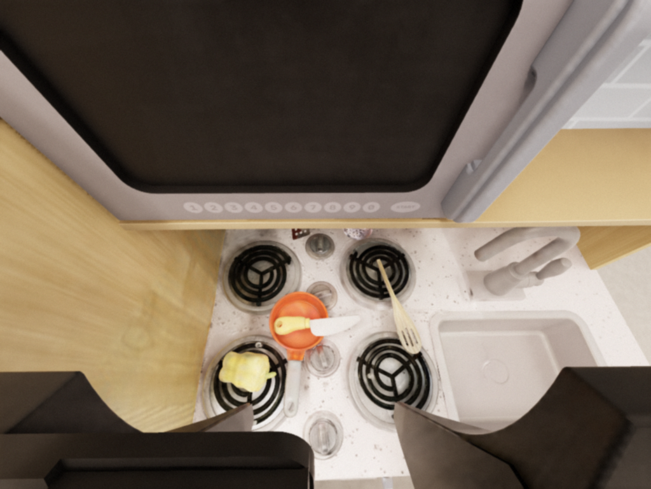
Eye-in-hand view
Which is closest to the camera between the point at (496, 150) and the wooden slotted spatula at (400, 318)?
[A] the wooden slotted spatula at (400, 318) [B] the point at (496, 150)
[B] the point at (496, 150)
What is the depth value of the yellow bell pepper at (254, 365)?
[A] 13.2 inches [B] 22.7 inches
[A] 13.2 inches
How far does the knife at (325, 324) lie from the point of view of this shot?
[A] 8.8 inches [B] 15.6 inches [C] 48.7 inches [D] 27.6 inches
[B] 15.6 inches
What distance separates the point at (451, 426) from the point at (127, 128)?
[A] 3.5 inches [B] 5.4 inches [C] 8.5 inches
[C] 8.5 inches
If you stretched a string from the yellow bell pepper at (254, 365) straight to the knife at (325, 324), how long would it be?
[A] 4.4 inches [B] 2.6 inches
[A] 4.4 inches
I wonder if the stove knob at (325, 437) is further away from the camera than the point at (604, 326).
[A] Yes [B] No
[B] No
